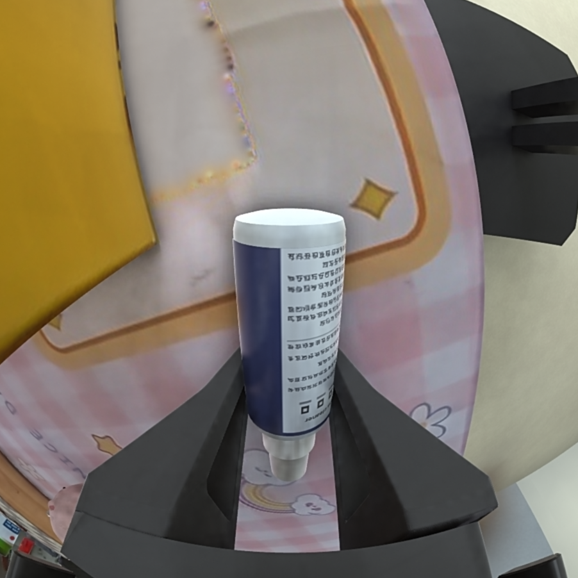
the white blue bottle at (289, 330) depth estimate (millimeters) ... 75
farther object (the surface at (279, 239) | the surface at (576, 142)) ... surface at (576, 142)
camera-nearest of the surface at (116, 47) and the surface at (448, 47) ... surface at (116, 47)
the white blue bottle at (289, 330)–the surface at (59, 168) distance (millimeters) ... 70
